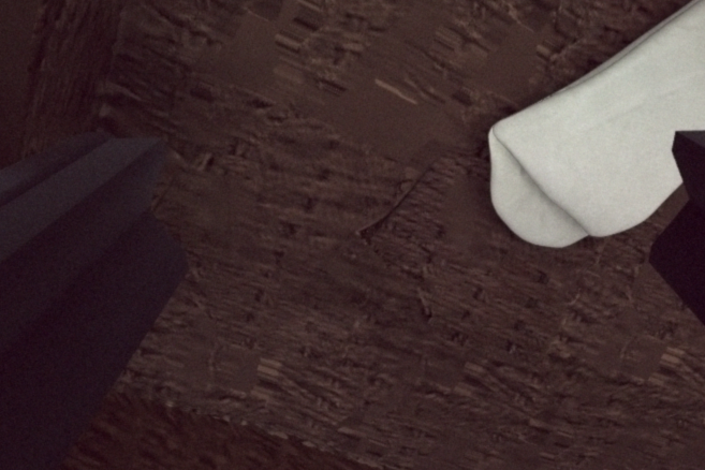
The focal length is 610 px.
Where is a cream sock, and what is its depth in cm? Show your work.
Location: (603, 178)
Opposite edges: (588, 74), (666, 199)
Apparent size = √((666 - 588)² + (199 - 74)²) = 147 px
Physical size ≈ 5.7 cm
Depth = focal length × physical size / apparent size = 610 × 5.7 / 147 = 23.7 cm
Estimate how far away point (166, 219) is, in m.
0.227
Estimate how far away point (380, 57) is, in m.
0.213
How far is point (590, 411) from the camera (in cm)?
28.7
